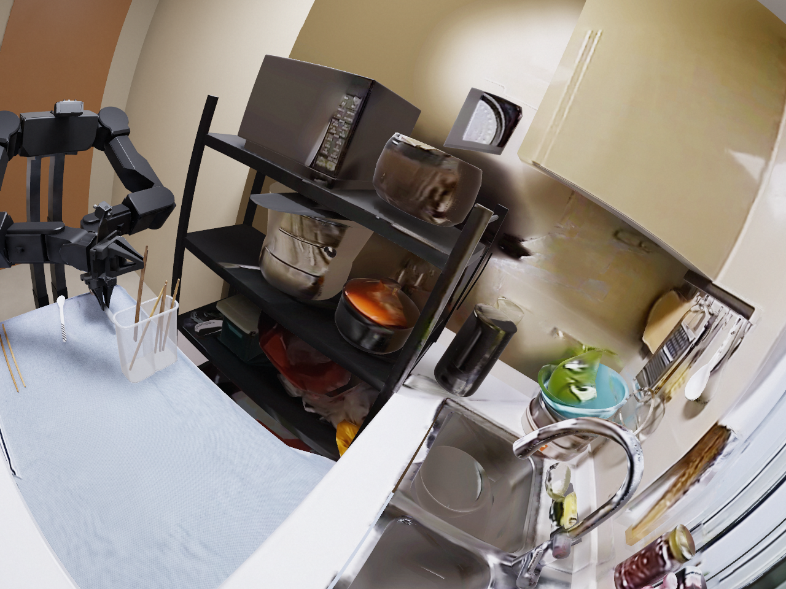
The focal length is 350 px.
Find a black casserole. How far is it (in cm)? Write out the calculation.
Position in the image: (387, 318)
Opposite edges: (357, 347), (392, 278)
Size in the image = sqrt((392 - 357)^2 + (347 - 278)^2) = 77 px
Physical size ≈ 22.1 cm
Depth = focal length * physical size / size in the image = 350 * 22.1 / 77 = 100.5 cm
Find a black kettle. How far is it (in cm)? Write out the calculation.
Position in the image: (453, 365)
Opposite edges: (447, 391), (500, 311)
Size in the image = sqrt((500 - 447)^2 + (391 - 311)^2) = 96 px
Physical size ≈ 28.0 cm
Depth = focal length * physical size / size in the image = 350 * 28.0 / 96 = 102.1 cm
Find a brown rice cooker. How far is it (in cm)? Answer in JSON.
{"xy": [447, 199], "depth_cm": 74.1}
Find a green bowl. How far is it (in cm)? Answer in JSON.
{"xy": [579, 383], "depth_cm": 82.6}
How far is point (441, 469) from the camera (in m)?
0.862
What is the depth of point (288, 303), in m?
1.043
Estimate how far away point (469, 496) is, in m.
0.797
